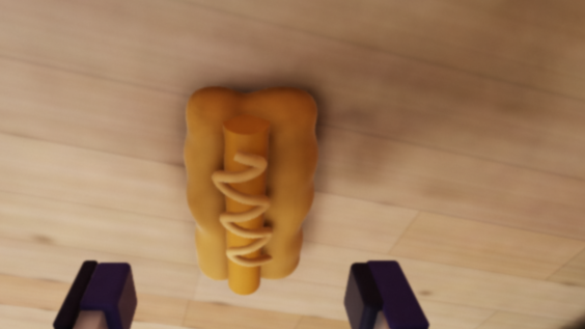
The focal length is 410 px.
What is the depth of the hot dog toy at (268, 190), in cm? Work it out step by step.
Physical size ~ 5.3 cm
Endpoints: (185, 190), (314, 190)
Size in the image = 314 - 185 = 129 px
Distance from the camera = focal length * physical size / size in the image = 410 * 5.3 / 129 = 16.8 cm
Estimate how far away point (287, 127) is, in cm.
13.8
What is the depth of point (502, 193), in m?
0.184
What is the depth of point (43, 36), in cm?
13.6
